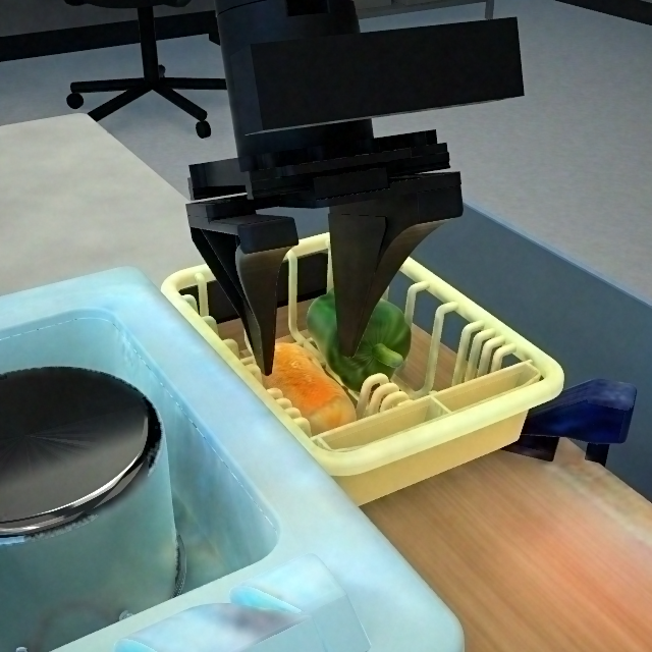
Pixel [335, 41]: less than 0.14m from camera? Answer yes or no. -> no
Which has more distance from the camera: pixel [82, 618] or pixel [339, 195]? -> pixel [339, 195]
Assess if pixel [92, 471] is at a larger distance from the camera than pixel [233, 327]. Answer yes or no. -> no
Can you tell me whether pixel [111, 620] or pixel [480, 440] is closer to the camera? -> pixel [111, 620]
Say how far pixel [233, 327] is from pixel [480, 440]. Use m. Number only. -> 0.208
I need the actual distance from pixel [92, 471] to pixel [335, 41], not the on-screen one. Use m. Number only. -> 0.151
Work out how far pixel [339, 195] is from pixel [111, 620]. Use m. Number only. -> 0.166
